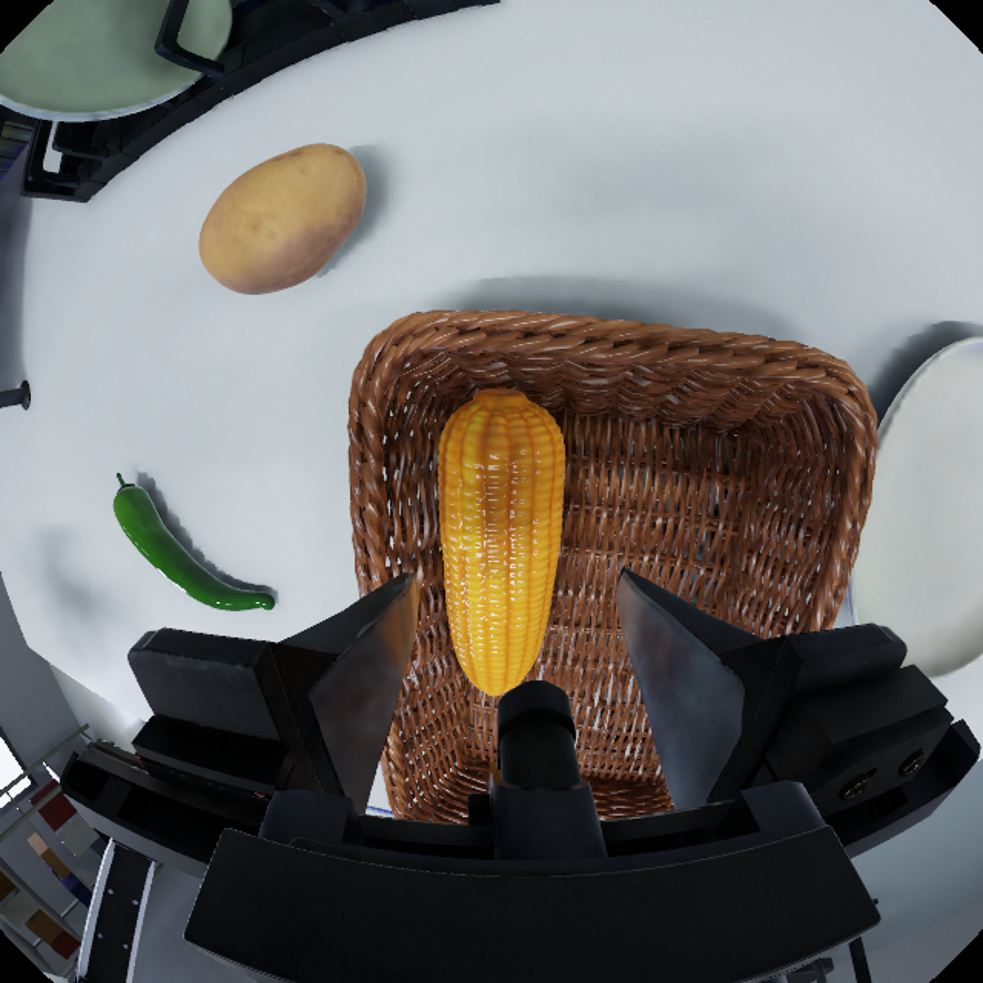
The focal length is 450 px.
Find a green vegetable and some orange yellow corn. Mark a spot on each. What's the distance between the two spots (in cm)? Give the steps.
Green vegetable: at (168, 558), depth ~ 25.9 cm
Orange yellow corn: at (521, 452), depth ~ 14.9 cm
Offset in the image plane ~ 24.3 cm
Depth offset = 25.9 - 14.9 = 11.0 cm
Total distance = sqrt(offset in the image plane**2 + depth offset**2) = sqrt(24.3**2 + 11.0**2) = 26.7 cm
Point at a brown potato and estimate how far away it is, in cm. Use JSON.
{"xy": [280, 205], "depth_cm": 14.7}
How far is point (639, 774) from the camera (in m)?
0.231
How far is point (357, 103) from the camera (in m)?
0.181
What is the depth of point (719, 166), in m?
0.156
